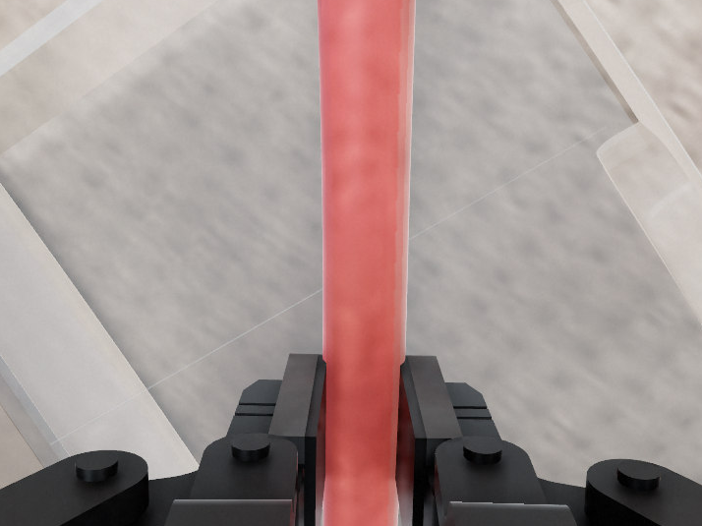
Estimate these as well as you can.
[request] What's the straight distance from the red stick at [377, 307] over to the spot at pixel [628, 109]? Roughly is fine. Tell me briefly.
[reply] About 6 cm, straight-line.
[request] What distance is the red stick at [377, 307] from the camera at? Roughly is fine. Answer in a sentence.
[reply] The red stick at [377, 307] sits about 14 cm away.
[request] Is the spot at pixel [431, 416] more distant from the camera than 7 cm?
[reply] yep
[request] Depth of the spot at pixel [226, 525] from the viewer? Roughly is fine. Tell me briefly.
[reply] About 9 cm.
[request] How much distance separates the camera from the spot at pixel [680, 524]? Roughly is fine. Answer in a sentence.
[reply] I'd say 10 cm.
